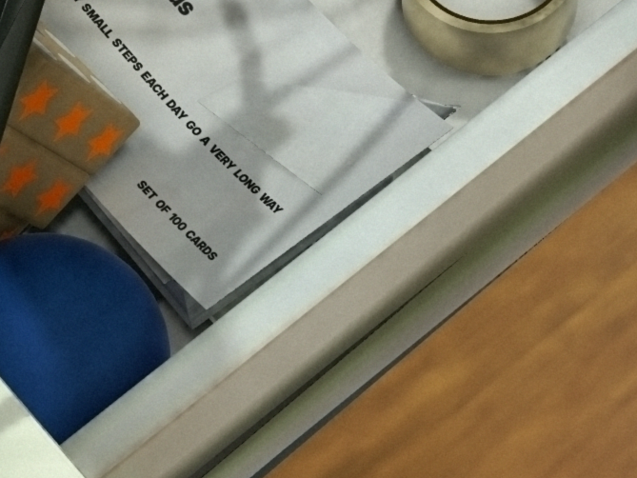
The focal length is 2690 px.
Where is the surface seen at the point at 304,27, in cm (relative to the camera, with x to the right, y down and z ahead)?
(-0.4, -5.5, 69.4)

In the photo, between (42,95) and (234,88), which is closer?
(42,95)

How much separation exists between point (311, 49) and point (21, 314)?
11.0cm

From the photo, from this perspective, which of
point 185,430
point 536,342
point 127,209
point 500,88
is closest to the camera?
point 185,430

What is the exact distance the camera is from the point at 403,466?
1.211 metres

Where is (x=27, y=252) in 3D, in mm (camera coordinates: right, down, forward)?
(-70, 3, 646)

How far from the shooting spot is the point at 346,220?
642 mm

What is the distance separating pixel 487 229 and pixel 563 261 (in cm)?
57.8

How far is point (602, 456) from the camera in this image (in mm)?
1207

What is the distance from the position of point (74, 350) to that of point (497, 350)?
0.616 m

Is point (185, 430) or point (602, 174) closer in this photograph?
point (185, 430)

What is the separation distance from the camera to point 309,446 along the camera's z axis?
121.7cm

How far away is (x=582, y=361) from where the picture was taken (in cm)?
122.7

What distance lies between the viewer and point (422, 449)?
1.213 metres

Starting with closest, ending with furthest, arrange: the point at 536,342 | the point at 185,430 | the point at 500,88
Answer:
1. the point at 185,430
2. the point at 500,88
3. the point at 536,342

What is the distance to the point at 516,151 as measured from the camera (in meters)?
0.652

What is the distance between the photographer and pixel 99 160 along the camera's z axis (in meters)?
0.673

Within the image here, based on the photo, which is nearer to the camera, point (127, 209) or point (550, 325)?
point (127, 209)

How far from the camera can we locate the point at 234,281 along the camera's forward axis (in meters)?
0.647

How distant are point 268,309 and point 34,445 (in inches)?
8.62

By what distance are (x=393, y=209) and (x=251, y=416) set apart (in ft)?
0.204

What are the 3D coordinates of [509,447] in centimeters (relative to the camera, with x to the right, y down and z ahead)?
(8.6, 9.4, 121.2)
